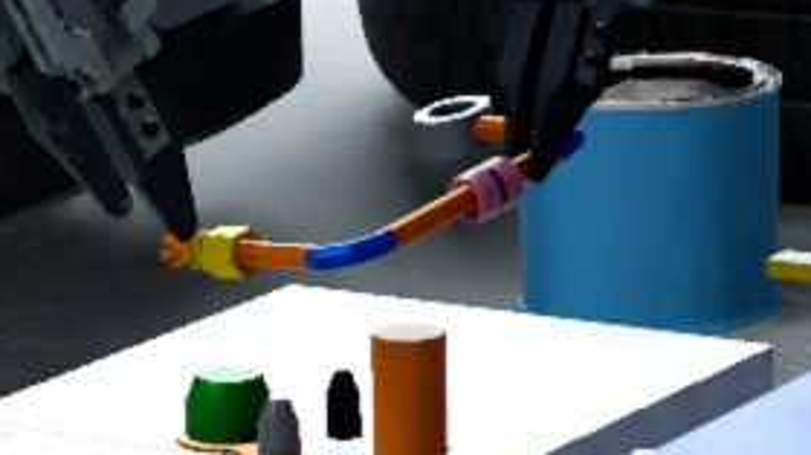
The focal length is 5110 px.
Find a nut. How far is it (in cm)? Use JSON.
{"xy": [227, 239], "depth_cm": 171.0}
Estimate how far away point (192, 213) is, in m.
1.529
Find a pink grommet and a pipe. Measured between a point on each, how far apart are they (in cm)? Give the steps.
Pink grommet: at (505, 175), depth ≈ 170.6 cm
Pipe: at (418, 218), depth ≈ 168.7 cm
Difference in the image plane ≈ 3.4 cm
Depth difference = 170.6 - 168.7 = 1.9 cm
Straight-line distance = √(difference in the image plane² + depth difference²) = √(3.4² + 1.9²) = 3.9 cm
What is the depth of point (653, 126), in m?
1.876
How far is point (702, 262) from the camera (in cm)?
189.2
